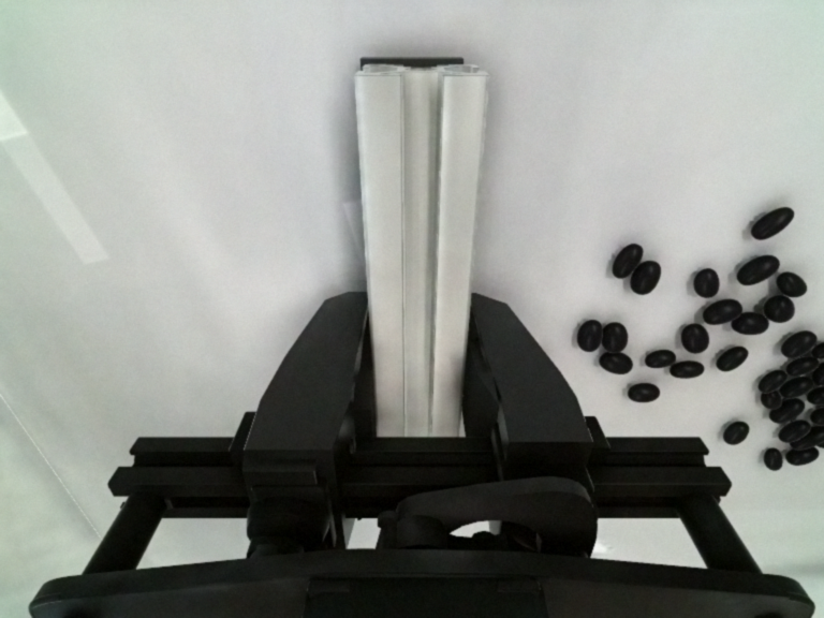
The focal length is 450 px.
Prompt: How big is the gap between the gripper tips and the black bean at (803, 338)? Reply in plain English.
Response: Straight-line range from the fingertips to the black bean at (803, 338): 101 millimetres.

